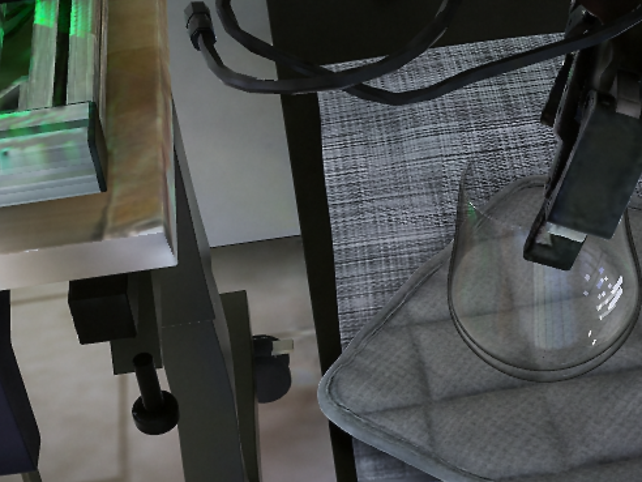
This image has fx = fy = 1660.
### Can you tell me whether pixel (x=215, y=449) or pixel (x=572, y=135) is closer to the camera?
Pixel (x=572, y=135)

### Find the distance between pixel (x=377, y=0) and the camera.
1.057 metres

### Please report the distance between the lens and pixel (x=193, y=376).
1.389 metres

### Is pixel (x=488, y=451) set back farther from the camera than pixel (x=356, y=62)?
No

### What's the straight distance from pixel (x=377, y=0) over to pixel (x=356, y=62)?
0.070 metres

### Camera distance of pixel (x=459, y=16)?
1.033 metres

